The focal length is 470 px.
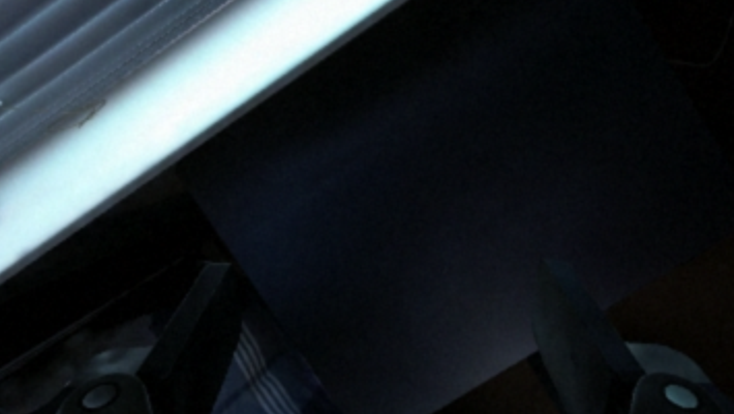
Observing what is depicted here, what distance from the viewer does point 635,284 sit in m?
0.484

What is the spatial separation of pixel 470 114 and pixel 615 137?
14.8cm

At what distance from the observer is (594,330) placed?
3.46 inches

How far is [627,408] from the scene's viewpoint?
0.074 metres

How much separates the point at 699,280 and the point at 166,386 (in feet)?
4.561

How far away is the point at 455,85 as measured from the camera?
461 mm

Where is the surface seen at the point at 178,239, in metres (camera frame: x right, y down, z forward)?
(-0.261, 0.040, 0.678)

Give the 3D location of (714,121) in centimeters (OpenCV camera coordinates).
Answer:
(78.1, -19.8, 99.9)

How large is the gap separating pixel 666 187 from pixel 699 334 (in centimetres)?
95.5

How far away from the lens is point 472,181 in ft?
1.562

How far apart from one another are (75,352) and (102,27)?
0.483 meters

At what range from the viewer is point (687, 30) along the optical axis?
41.49 inches

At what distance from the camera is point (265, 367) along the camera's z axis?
65.4cm

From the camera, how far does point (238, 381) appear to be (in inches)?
24.34

